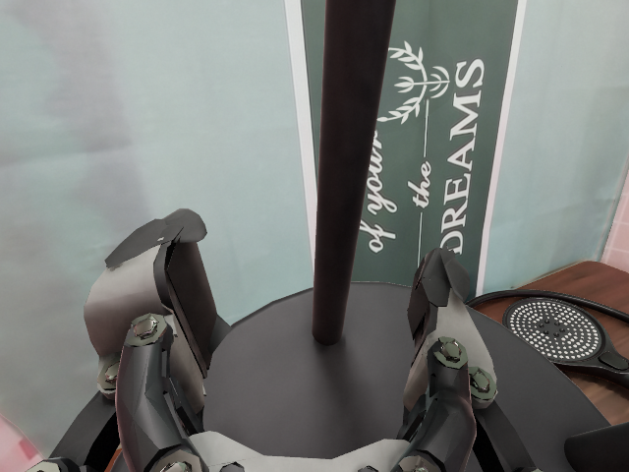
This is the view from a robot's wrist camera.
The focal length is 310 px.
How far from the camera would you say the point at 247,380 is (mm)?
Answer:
198 mm.
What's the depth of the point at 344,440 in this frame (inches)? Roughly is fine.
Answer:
7 in.
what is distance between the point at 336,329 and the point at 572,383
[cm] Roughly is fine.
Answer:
17 cm.
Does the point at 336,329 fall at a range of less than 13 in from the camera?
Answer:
Yes.
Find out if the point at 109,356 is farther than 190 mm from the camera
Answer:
No.
